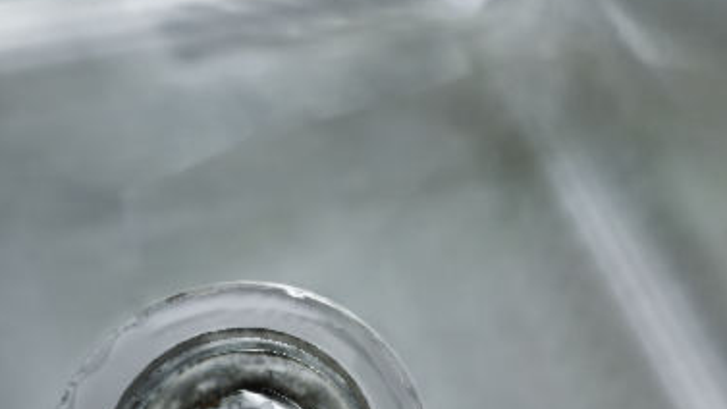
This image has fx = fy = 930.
Measured from the camera, the spot at pixel column 87, row 149 is 339 millimeters away.
Measured from the camera, the spot at pixel column 315, row 78 is 372 millimeters away.
Measured from the camera, the spot at pixel column 444, row 382 is 310 millimeters away.
